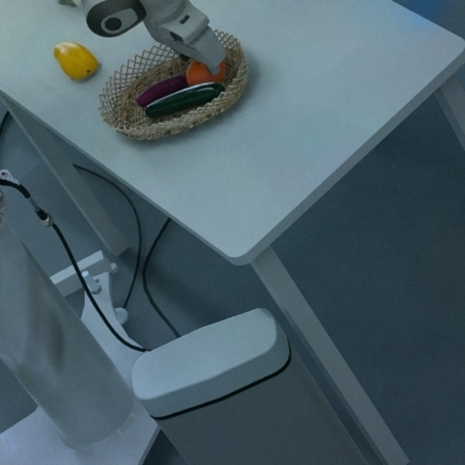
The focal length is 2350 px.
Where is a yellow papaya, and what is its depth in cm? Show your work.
Pixel: (79, 65)
Edges: (62, 71), (86, 47)
Size in pixels = sqrt((86 - 62)^2 + (71 - 47)^2) = 34 px
True size: about 6.8 cm
Distance = focal length * true size / size in pixels = 2350 * 6.8 / 34 = 470.0 cm
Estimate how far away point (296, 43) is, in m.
4.513
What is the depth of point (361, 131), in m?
4.265
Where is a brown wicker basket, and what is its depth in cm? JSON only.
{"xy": [180, 121], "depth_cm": 443.6}
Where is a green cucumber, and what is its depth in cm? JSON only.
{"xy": [175, 102], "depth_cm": 448.9}
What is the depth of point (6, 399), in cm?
537.2
